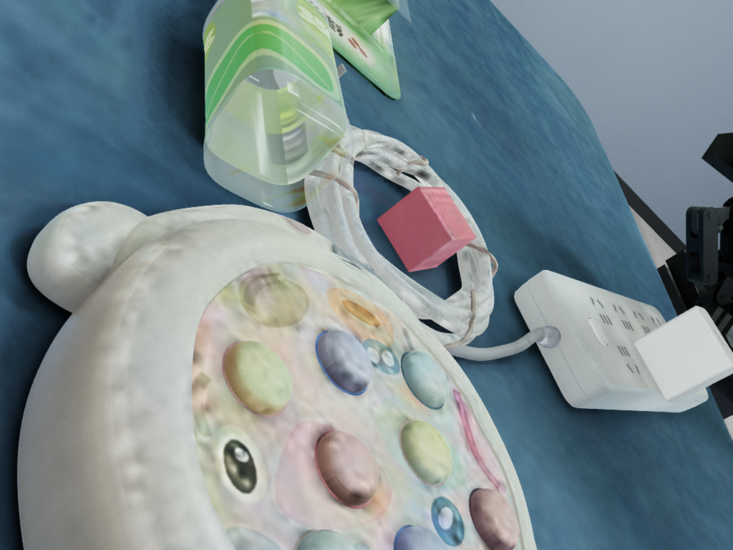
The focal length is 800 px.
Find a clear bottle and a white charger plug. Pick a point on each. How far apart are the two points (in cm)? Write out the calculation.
Clear bottle: pixel (294, 130), depth ~ 33.1 cm
White charger plug: pixel (698, 365), depth ~ 55.5 cm
Gap in the image plane ~ 28.8 cm
Depth gap = 55.5 - 33.1 = 22.4 cm
Total distance = sqrt(gap in the image plane**2 + depth gap**2) = sqrt(28.8**2 + 22.4**2) = 36.5 cm
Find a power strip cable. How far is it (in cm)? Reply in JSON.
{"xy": [462, 353], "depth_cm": 42.5}
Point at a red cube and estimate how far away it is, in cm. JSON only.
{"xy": [418, 233], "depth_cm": 44.1}
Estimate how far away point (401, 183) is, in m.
0.49
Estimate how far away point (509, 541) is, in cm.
26.9
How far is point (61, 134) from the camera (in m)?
0.29
